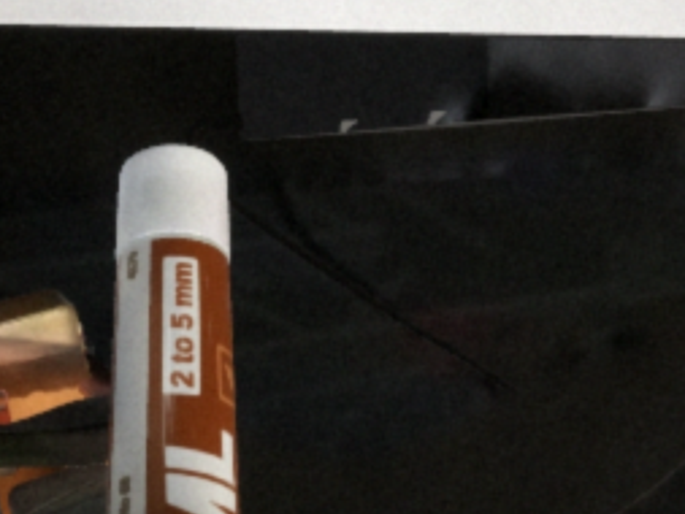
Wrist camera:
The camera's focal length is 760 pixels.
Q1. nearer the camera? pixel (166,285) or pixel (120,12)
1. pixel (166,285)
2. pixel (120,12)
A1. 1. pixel (166,285)

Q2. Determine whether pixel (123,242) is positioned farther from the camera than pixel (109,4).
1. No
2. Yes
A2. 1. No

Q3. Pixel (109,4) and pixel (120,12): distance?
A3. 7 millimetres

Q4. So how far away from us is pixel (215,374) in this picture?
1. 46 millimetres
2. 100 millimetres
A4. 2. 100 millimetres

